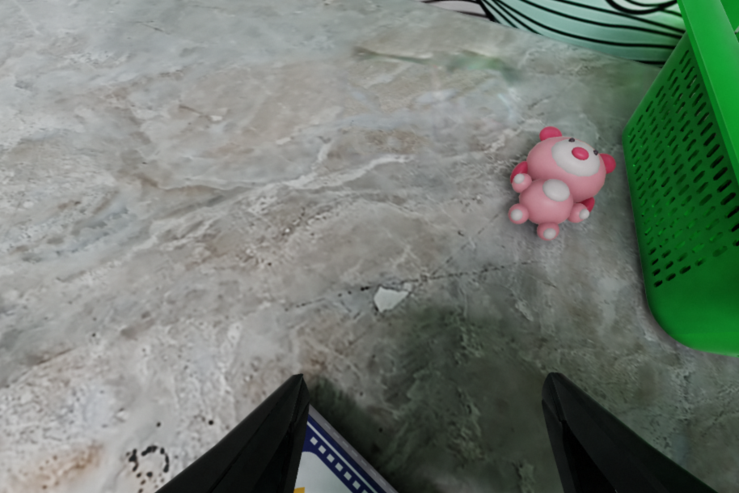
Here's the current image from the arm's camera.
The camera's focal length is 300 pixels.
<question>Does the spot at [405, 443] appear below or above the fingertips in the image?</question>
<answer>below</answer>
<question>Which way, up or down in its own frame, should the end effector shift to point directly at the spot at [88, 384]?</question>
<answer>down</answer>
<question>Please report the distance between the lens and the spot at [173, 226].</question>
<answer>18.5 centimeters</answer>
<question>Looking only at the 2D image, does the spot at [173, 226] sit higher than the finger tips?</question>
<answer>yes</answer>
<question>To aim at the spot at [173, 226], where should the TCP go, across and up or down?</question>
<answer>left: 15.6 centimeters / up: 1.4 centimeters</answer>
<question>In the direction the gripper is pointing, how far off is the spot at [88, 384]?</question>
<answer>3.2 centimeters</answer>
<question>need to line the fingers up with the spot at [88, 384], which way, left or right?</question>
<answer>left</answer>
